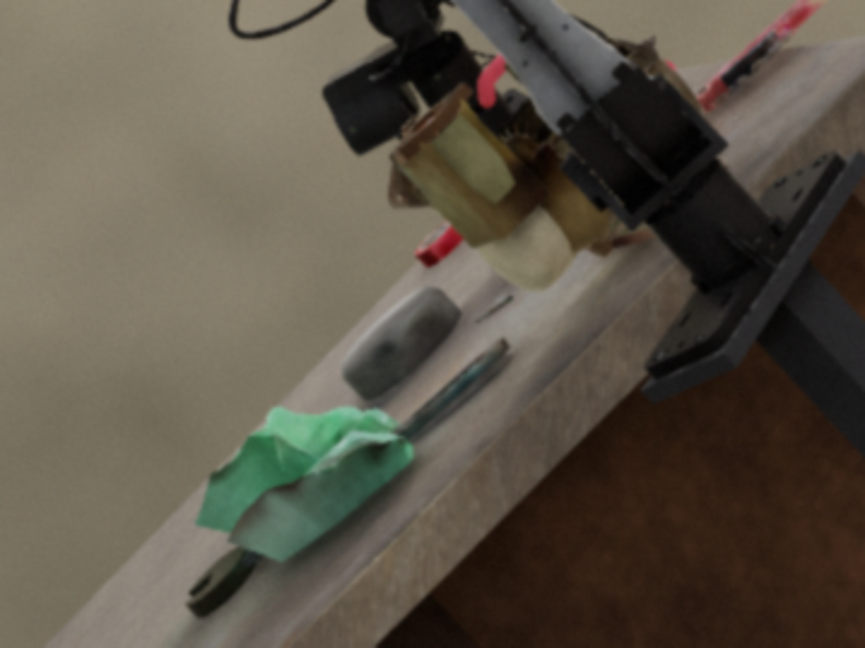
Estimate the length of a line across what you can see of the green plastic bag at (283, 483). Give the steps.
Physical size ~ 16.1 cm
Edges: (226, 532), (373, 409)
Size in pixels = sqrt((373 - 226)**2 + (532 - 409)**2) = 192 px
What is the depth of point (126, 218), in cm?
324.2
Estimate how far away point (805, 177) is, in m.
1.585
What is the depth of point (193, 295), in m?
3.253
